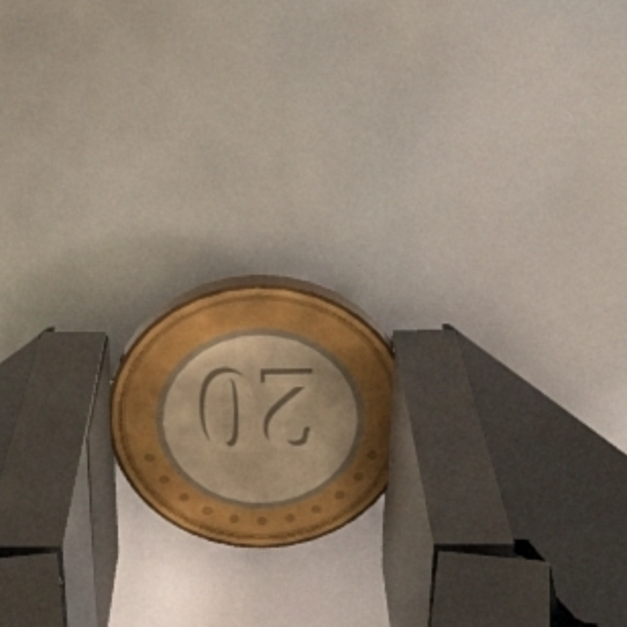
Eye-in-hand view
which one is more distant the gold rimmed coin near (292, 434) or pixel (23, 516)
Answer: the gold rimmed coin near (292, 434)
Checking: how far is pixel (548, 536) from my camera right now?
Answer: 11.3cm
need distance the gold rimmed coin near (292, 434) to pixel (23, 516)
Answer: 3.8cm
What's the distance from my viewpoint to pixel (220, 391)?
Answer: 14.3cm
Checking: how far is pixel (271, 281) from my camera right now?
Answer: 13.8cm
